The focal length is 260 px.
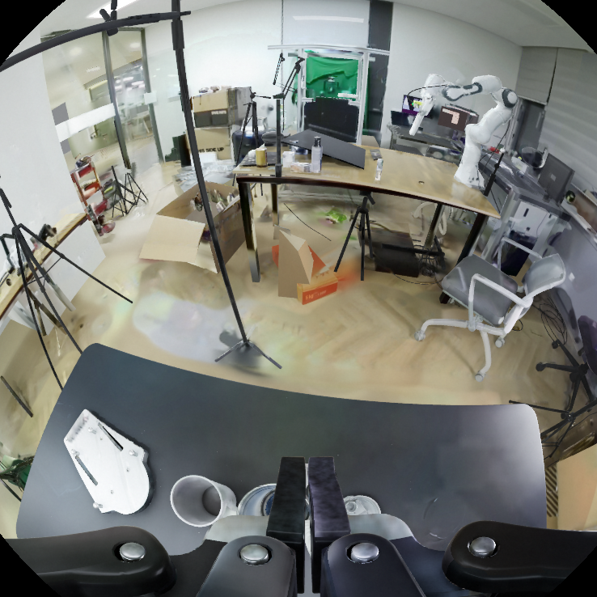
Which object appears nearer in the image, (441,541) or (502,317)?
(441,541)

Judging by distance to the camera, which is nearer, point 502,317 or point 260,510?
point 260,510

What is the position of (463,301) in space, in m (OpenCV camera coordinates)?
(0.841, 0.013, 1.161)

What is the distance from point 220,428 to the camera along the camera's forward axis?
48.6 cm

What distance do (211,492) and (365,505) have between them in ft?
0.954

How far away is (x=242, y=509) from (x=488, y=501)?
20.35 inches

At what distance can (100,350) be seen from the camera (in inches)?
23.57

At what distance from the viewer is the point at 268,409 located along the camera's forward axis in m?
0.519

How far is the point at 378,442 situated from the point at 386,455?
33mm

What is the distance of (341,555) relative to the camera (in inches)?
0.99

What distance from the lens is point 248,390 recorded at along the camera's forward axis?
549mm

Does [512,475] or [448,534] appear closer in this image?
[448,534]

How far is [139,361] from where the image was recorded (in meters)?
0.586

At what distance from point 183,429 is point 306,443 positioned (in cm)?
26.1

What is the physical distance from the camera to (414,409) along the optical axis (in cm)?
50.7

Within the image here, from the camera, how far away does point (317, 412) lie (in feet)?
1.685

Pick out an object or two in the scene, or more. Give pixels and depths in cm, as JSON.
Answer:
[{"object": "metal mounting plate", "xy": [129, 472], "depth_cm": 37.8}, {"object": "white mug", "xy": [186, 494], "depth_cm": 32.8}]

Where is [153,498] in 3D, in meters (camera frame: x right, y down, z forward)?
(-0.294, 0.400, 0.364)
